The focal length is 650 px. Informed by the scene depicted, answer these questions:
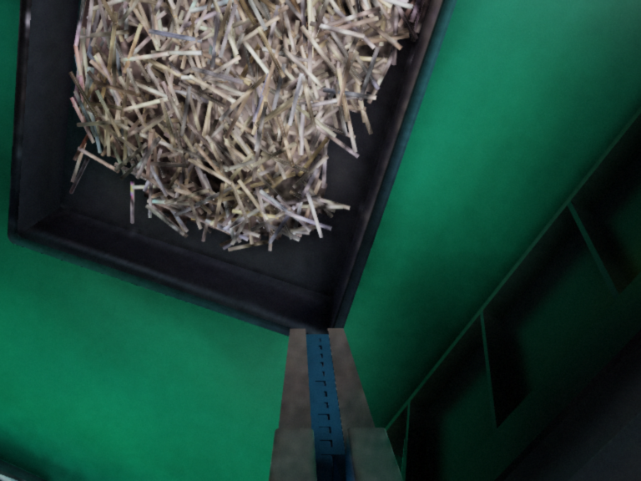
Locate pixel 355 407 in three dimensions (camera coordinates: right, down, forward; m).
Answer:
(0.006, 0.029, 0.114)

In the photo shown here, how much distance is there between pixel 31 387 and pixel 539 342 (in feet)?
1.06

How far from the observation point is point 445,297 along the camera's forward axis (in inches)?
13.62

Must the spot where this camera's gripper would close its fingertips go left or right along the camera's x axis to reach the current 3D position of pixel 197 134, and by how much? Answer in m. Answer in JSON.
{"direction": "left", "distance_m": 0.060}

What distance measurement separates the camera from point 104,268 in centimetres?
32.5

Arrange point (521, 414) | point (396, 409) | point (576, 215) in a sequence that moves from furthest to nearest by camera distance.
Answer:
point (396, 409) > point (576, 215) > point (521, 414)

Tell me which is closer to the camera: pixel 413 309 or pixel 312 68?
pixel 312 68

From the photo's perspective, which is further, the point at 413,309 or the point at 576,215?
the point at 413,309

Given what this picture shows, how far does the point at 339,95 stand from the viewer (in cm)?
30.3

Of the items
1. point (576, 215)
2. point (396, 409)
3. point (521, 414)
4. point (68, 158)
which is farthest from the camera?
point (396, 409)

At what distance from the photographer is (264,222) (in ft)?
1.10

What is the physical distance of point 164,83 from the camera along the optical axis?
309mm

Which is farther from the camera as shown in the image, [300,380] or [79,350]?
[79,350]

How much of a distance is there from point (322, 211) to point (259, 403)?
0.14 meters

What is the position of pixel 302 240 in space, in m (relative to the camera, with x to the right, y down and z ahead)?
(-0.010, 0.000, 0.343)

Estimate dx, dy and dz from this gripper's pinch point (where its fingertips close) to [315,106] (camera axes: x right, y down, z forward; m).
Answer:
(-0.002, -0.092, 0.158)

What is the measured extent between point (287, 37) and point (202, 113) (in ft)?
0.19

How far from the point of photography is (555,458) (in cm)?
21.6

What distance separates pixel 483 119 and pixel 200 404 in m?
0.24

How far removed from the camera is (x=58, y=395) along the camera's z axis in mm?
421

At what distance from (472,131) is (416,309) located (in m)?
0.10

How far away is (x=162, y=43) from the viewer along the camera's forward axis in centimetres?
30.9

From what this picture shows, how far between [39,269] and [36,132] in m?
0.10

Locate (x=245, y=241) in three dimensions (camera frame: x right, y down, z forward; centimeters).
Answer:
(-4.0, 0.1, 34.9)

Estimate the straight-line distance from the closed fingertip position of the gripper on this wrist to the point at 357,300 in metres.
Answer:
0.21

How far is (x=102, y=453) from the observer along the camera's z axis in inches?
17.18

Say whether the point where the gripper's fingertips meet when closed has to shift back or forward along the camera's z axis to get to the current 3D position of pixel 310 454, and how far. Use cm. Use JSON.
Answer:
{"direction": "back", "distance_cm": 5.7}
